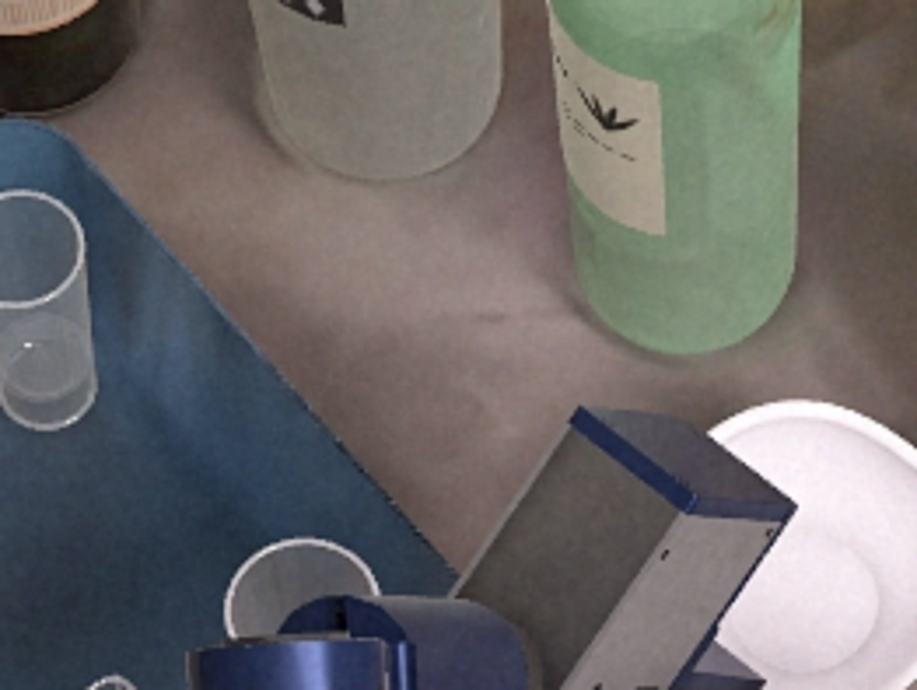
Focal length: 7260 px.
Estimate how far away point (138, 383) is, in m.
2.247
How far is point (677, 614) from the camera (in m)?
2.013
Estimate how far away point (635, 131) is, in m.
2.133
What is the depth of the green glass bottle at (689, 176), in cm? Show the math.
Real size ≈ 7.0 cm
Endpoints: (567, 176), (797, 176)
Apparent size = 797 − 567 = 230 px
Depth = focal length × real size ÷ apparent size = 7260 × 7.0 ÷ 230 = 221.0 cm
